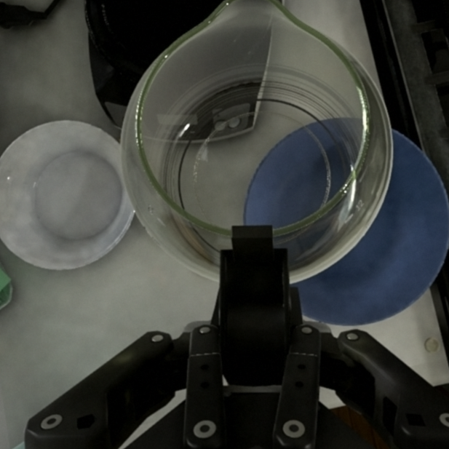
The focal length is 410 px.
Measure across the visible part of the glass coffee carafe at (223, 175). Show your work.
Physical size: about 12.4 cm
Edge pixels: (123, 119), (353, 248)
Apparent size = sqrt((353 - 123)^2 + (248 - 119)^2) = 264 px
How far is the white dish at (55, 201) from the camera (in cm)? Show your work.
Physical size: about 13.6 cm
Edge pixels: (42, 124), (74, 268)
Apparent size = sqrt((74 - 42)^2 + (268 - 124)^2) = 148 px
Depth = focal length * physical size / apparent size = 410 * 13.6 / 148 = 37.7 cm
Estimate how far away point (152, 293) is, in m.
0.40
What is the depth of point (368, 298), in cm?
36.2
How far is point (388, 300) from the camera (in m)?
0.35
